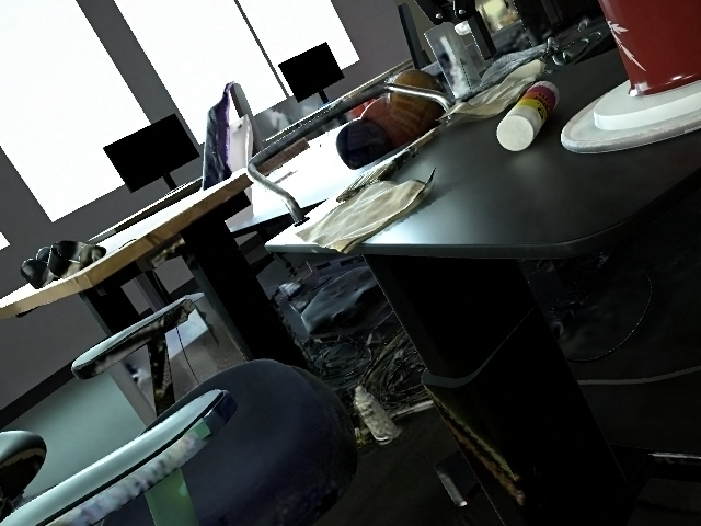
Question: Tell me the distance from the viewpoint to the white plate seen at (604, 132). Answer in cm. Round it.
Answer: Looks like 41 cm.

Question: Camera-to-paint brush seen at (391, 166) range? Answer in cm. Round it.
Answer: It's about 68 cm away.

Question: What's the distance between the office chair seen at (265, 467) and the glue stick seen at (544, 96)? Answer in cm. Round it.
Answer: The distance is about 46 cm.

